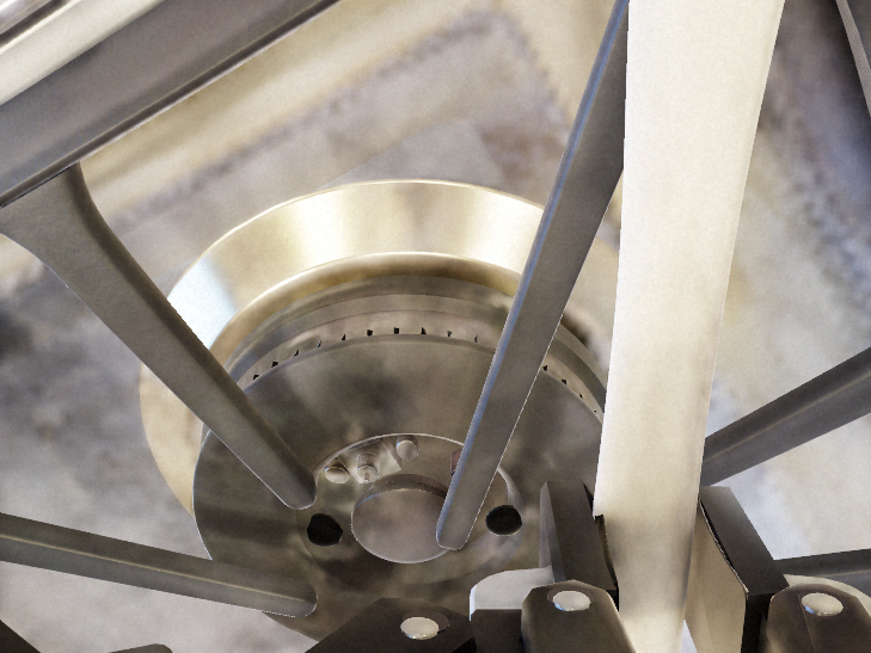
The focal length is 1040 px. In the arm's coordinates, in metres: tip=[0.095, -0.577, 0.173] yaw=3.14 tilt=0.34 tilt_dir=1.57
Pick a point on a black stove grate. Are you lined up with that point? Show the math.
Black stove grate: pixel (45, 155)
Going straight down, the gripper lands at: (566, 215)
Gap right in the image ≈ -0.099 m
Gap up in the image ≈ 0.048 m
Image right, in the arm's axes = (cos(yaw), sin(yaw)) = (cos(3.14), sin(3.14)) = (-1.000, 0.002)
Image up, in the arm's axes = (-sin(yaw), cos(yaw)) = (-0.002, -1.000)
Move = gap right × image right + gap up × image up = -0.099 × (-1.000, 0.002) + 0.048 × (-0.002, -1.000) = (0.099, -0.048) m
Target = tip + move = (0.095, -0.577) + (0.099, -0.048) = (0.194, -0.625) m
Length of the move = √(0.099² + (-0.048)²) = 0.110 m
Lined up (within 0.02 m)? 0.110 ≥ 0.02, so no
